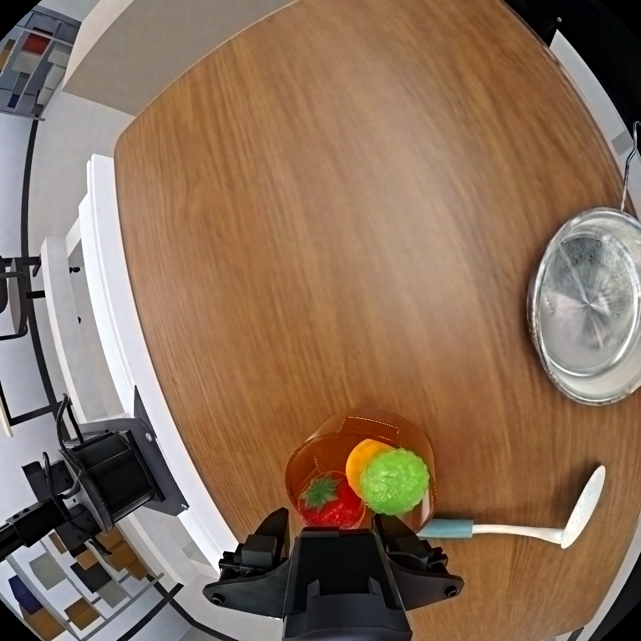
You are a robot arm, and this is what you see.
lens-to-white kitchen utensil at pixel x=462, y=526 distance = 13.9 cm.
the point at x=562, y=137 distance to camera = 10.3 cm.
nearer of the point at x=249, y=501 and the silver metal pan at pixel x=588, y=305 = The silver metal pan at pixel x=588, y=305.
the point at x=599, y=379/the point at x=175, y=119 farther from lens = The point at x=175, y=119.
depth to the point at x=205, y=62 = 17.6 cm.
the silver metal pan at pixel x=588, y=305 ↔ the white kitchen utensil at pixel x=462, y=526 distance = 15.3 cm.
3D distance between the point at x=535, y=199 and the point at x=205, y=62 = 28.2 cm.
